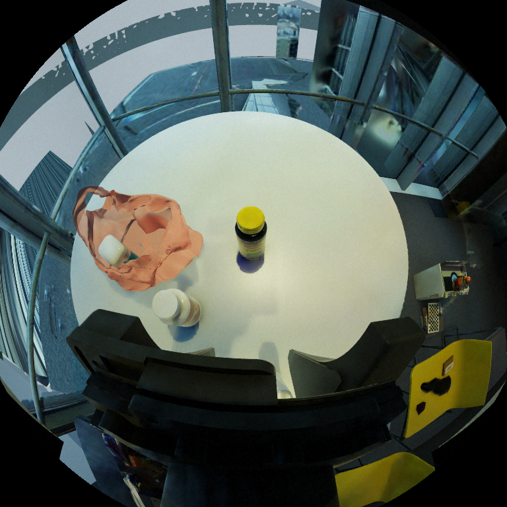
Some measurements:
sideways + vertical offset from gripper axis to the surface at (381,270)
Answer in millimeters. right by 270 millimeters, then down by 32 millimeters
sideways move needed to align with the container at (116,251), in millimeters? left by 224 millimeters
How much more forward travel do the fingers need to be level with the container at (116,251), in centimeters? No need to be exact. 14 centimeters
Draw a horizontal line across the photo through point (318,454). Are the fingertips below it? no
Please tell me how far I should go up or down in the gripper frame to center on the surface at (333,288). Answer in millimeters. down by 55 millimeters
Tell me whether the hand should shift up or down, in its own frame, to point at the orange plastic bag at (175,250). up
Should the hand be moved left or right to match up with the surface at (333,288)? right
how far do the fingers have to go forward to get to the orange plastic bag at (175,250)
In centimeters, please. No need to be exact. 14 centimeters
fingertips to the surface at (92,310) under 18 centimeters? no
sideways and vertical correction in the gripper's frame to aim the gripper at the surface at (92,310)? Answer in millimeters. left by 361 millimeters, then down by 106 millimeters
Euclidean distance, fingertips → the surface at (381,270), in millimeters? 343 millimeters
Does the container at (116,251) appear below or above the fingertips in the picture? above
